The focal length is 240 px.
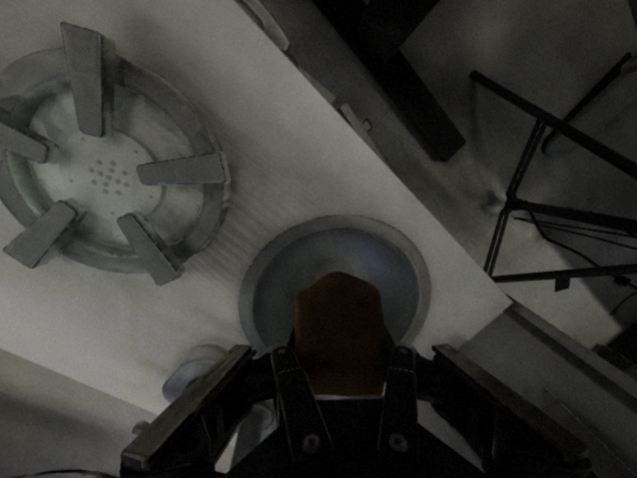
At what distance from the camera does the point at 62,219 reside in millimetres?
145

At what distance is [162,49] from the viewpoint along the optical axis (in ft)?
0.47

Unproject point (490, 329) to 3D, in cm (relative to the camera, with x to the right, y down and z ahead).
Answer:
(16.7, 8.6, 21.9)

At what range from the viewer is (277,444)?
0.08 metres

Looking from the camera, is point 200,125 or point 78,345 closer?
point 200,125

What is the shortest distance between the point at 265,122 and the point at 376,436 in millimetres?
170

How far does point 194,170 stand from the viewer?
0.14 metres

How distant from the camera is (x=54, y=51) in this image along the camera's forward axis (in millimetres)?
130

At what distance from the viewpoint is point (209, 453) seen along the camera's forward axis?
0.08m

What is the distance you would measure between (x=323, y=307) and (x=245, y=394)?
0.06m

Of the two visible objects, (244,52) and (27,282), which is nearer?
(244,52)

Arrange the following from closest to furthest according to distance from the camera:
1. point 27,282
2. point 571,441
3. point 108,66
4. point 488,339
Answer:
1. point 571,441
2. point 108,66
3. point 27,282
4. point 488,339

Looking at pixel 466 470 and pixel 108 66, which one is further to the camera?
pixel 108 66

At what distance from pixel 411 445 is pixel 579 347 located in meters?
0.19

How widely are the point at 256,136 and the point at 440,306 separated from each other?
0.21 metres

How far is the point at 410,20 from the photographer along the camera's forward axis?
335 mm

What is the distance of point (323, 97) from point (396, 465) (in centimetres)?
17.9

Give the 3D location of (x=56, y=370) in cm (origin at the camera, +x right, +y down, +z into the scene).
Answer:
(-21.3, 10.8, 20.8)

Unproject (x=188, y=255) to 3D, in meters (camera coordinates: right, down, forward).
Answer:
(-0.088, 0.011, 0.170)

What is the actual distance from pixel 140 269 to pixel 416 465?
18.8 cm

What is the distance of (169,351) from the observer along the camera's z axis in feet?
0.69

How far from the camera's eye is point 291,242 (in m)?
0.18

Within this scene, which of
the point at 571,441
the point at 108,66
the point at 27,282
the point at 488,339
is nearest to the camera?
the point at 571,441
